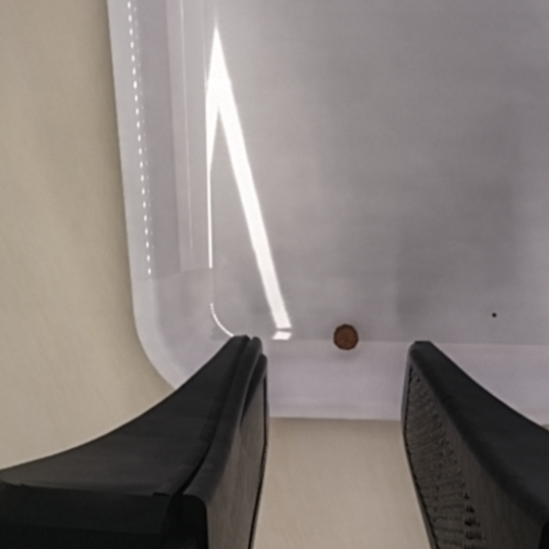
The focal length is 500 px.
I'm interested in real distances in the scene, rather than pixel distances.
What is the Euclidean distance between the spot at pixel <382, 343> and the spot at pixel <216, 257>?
My estimate is 5.4 cm.
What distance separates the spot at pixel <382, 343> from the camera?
Somewhere near 14.9 cm.
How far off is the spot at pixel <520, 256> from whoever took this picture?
About 13.7 cm.
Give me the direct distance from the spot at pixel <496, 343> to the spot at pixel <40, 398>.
It comes to 14.2 cm.
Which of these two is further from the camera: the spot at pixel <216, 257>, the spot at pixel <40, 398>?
I'd go with the spot at pixel <40, 398>.
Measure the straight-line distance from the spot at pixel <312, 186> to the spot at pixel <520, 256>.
Roughly 6.0 cm in a straight line.
